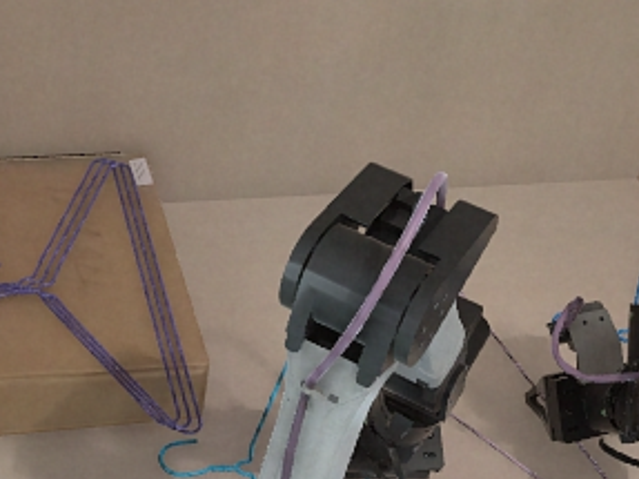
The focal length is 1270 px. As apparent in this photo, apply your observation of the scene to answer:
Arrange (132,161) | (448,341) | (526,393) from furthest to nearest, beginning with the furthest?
(132,161)
(526,393)
(448,341)

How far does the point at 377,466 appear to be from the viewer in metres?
1.137

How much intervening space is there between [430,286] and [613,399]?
20.66 inches

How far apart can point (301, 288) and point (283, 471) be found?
0.423 ft

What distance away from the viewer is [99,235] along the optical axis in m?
1.353

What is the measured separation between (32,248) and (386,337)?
651 millimetres

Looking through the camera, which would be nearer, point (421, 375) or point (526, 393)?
point (421, 375)

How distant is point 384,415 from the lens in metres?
1.079

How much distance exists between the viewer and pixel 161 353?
1223 millimetres

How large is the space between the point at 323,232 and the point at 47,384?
49.4cm

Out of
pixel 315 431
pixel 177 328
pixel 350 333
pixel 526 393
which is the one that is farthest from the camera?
pixel 526 393

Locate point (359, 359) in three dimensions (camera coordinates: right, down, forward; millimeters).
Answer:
(24, 73, 778)

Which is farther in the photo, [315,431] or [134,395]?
[134,395]

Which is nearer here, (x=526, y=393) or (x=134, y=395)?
(x=134, y=395)

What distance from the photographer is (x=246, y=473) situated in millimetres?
1222

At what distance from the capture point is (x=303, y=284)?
0.780 meters

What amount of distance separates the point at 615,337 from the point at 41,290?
0.575 metres

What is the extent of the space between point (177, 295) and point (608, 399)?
43.5cm

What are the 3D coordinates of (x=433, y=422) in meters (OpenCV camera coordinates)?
(0.095, 0.153, 1.069)

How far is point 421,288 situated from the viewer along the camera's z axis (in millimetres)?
761

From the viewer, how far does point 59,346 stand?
3.976ft

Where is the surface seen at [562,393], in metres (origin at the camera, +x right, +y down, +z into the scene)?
(0.237, 0.151, 1.266)

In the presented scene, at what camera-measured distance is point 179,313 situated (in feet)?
4.187
